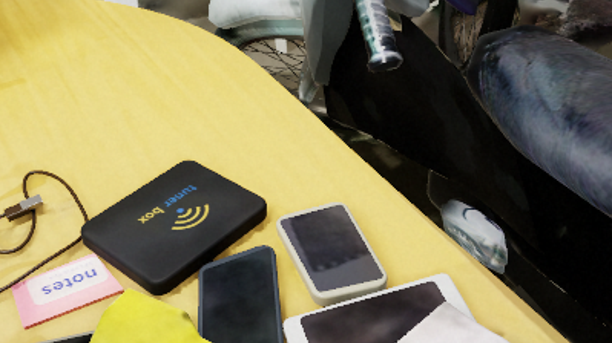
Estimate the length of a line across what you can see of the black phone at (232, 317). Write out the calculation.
True size ≈ 6.2 cm
Edge pixels: (198, 320), (280, 313)
Size in pixels = √((280 − 198)² + (320 − 313)²) = 82 px
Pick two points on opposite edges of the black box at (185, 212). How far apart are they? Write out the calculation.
True size ≈ 12.7 cm
Edge pixels: (113, 267), (229, 180)
Size in pixels = √((229 − 113)² + (267 − 180)²) = 145 px
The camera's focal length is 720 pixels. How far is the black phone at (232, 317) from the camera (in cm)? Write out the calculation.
Distance from the camera = focal length × true size ÷ size in pixels = 720 × 6.2 ÷ 82 = 54.4 cm
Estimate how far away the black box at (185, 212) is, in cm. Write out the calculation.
Distance from the camera = focal length × true size ÷ size in pixels = 720 × 12.7 ÷ 145 = 63.1 cm
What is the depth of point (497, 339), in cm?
52.0
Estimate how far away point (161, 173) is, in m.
0.667
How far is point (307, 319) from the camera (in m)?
0.548
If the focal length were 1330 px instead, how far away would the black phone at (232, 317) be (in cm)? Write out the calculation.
Distance from the camera = focal length × true size ÷ size in pixels = 1330 × 6.2 ÷ 82 = 100.6 cm
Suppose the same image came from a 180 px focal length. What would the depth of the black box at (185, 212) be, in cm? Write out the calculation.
Distance from the camera = focal length × true size ÷ size in pixels = 180 × 12.7 ÷ 145 = 15.8 cm
